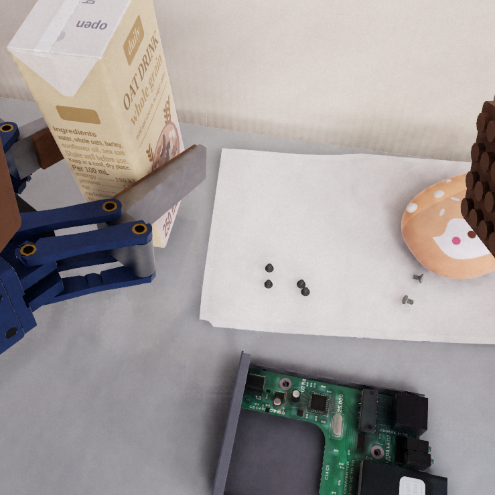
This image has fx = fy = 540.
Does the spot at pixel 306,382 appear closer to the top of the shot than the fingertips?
no
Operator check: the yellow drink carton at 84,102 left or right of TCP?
left
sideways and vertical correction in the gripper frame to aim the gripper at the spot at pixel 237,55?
left: 0.004 meters, then down: 0.035 meters
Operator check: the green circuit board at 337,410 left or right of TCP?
right
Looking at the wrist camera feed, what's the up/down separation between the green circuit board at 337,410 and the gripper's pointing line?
down: 0.176 meters
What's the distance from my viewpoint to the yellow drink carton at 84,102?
0.212 meters
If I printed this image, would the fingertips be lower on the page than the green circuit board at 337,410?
no
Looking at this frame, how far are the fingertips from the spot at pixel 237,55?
0.272 meters
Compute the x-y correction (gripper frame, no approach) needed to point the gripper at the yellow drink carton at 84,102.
left: 0.062 meters, then down: 0.024 meters
